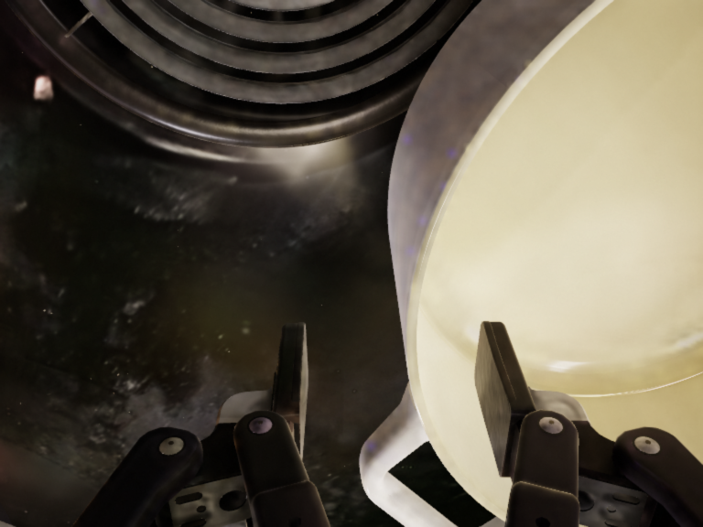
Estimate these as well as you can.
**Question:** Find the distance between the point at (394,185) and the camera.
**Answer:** 246 mm

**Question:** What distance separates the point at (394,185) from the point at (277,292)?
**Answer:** 101 mm

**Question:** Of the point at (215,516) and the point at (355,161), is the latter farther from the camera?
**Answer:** yes

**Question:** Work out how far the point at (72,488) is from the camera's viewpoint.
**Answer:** 370 mm

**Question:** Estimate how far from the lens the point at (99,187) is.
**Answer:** 282 mm

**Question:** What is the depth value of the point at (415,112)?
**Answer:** 236 mm

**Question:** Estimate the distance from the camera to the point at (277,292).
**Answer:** 319 mm

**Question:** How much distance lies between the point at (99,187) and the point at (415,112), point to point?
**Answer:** 146 mm

